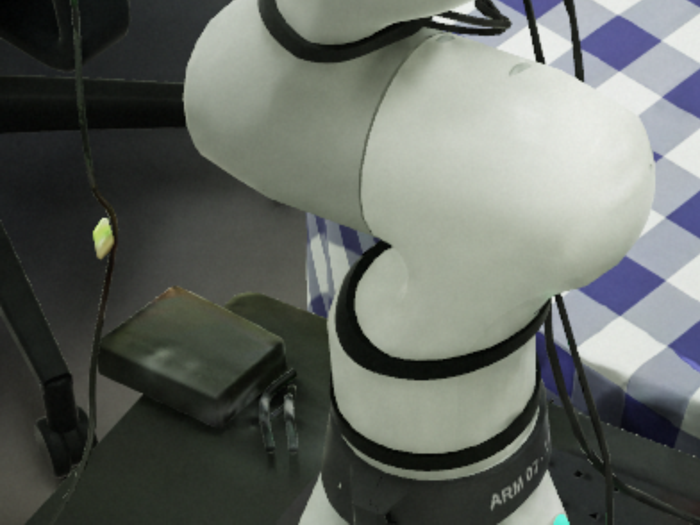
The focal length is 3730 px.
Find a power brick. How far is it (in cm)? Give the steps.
Position in the image: (229, 363)
Opposite edges: (168, 405), (218, 305)
Size in pixels = √((218 - 168)² + (405 - 305)²) = 112 px
True size ≈ 7.2 cm
Depth = focal length · true size / size in pixels = 3730 · 7.2 / 112 = 239.8 cm
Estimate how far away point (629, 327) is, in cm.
234.2
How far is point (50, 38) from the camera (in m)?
3.115
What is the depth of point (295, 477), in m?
2.242
